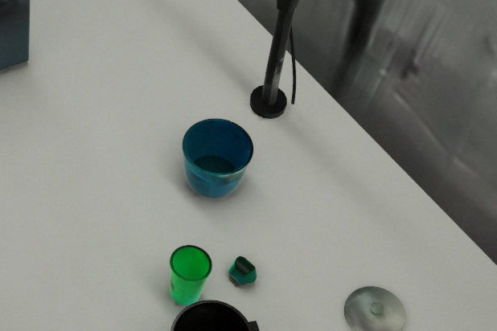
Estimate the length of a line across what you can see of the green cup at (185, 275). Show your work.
True span ≈ 5.7 cm
Edges: (170, 275), (208, 275)
Span in pixels = 208 − 170 = 38 px
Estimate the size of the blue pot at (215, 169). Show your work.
True span ≈ 12.1 cm
Edges: (217, 118), (217, 197)
Span in pixels = 197 − 118 = 79 px
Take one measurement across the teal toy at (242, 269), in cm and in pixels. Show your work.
True span ≈ 4.1 cm
Edges: (234, 261), (254, 281)
Span in pixels = √((254 − 234)² + (281 − 261)²) = 28 px
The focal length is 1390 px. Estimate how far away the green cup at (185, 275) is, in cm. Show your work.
Distance = focal length × true span / span in pixels = 1390 × 5.7 / 38 = 208.5 cm
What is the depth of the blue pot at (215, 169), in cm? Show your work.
Distance = focal length × true span / span in pixels = 1390 × 12.1 / 79 = 212.9 cm
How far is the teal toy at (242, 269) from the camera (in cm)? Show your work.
Distance = focal length × true span / span in pixels = 1390 × 4.1 / 28 = 203.5 cm
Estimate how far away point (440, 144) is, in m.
2.276
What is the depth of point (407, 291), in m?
2.071
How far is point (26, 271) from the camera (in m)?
2.032
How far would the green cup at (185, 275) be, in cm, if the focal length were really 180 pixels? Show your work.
Distance = focal length × true span / span in pixels = 180 × 5.7 / 38 = 27.0 cm
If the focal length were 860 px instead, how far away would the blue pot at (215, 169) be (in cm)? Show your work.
Distance = focal length × true span / span in pixels = 860 × 12.1 / 79 = 131.7 cm
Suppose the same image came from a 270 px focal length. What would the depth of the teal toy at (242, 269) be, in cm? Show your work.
Distance = focal length × true span / span in pixels = 270 × 4.1 / 28 = 39.5 cm
